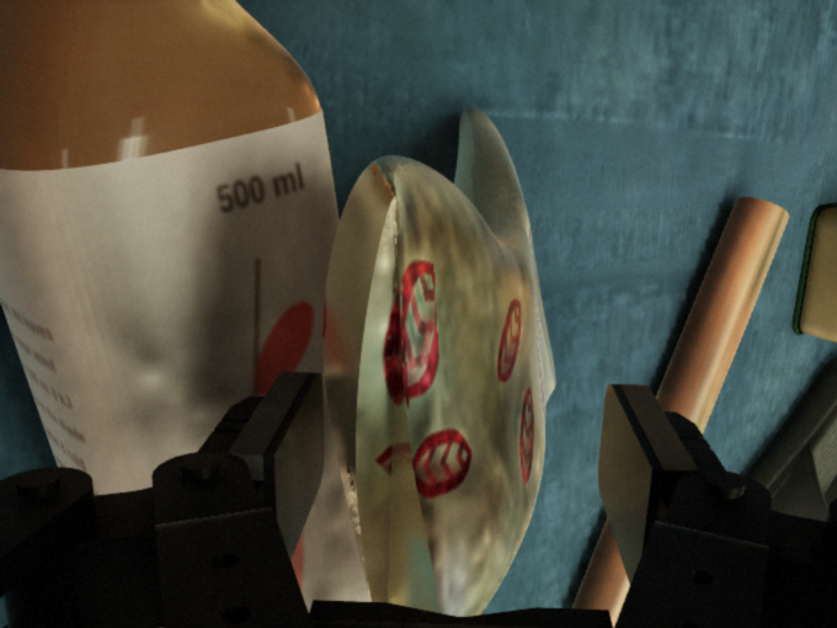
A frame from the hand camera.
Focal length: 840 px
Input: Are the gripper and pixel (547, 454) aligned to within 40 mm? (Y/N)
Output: N
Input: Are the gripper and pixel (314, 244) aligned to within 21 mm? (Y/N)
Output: N
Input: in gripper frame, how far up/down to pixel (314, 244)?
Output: 3.1 cm up
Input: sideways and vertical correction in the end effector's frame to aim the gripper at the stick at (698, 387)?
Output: 10.1 cm right, 6.9 cm down
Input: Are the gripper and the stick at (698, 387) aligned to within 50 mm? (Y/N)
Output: N
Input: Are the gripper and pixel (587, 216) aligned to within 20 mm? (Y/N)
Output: N
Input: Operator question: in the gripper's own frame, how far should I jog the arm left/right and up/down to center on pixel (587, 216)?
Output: 4.5 cm right, 1.0 cm up
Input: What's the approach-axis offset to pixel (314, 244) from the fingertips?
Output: 2.0 cm
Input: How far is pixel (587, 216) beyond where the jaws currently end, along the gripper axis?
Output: 17.4 cm
